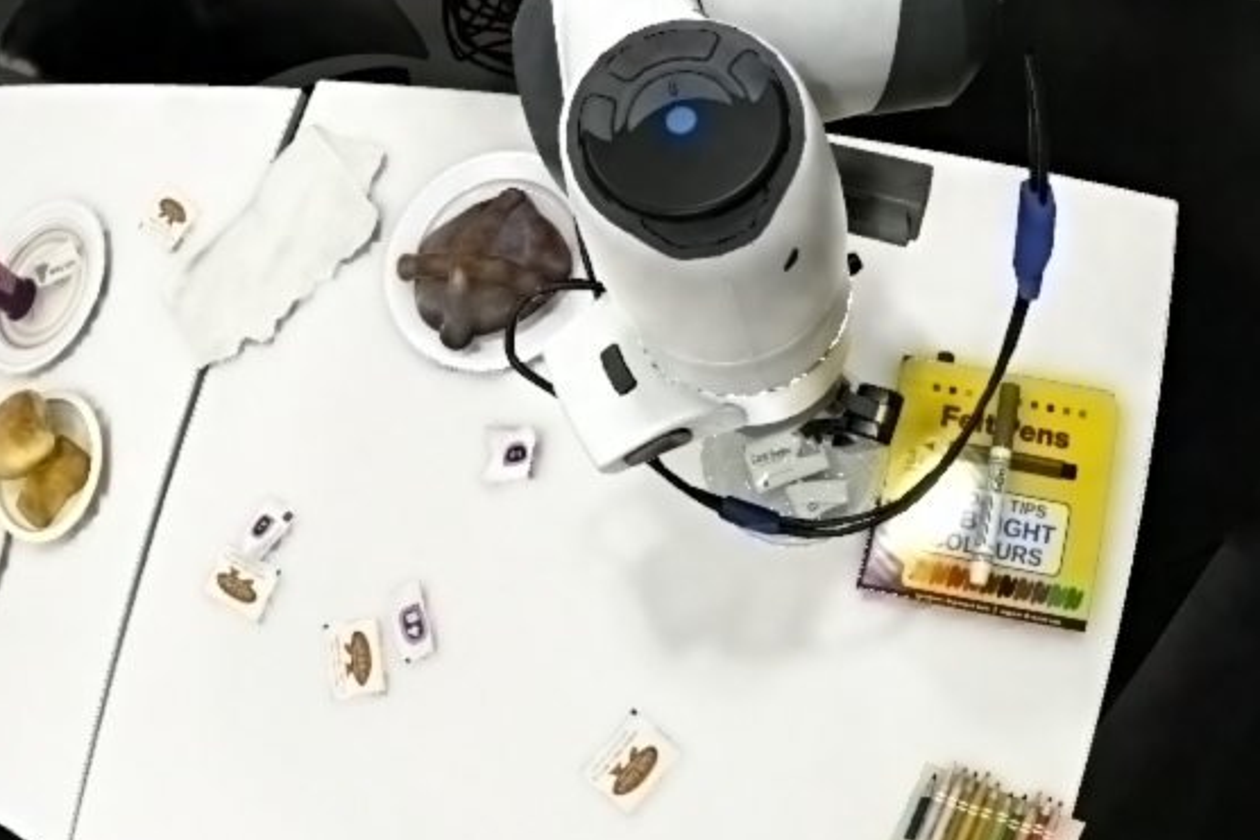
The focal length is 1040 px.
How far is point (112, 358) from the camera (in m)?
0.923
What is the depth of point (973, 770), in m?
0.627
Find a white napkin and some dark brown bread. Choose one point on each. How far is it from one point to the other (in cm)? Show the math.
White napkin: pixel (241, 290), depth ≈ 89.2 cm
Dark brown bread: pixel (461, 259), depth ≈ 77.9 cm
Difference in the image plane ≈ 20.7 cm
Depth difference = 89.2 - 77.9 = 11.3 cm
Distance = √(difference in the image plane² + depth difference²) = √(20.7² + 11.3²) = 23.6 cm
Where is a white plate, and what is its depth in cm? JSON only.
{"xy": [10, 352], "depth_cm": 95.9}
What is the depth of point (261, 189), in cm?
91.2
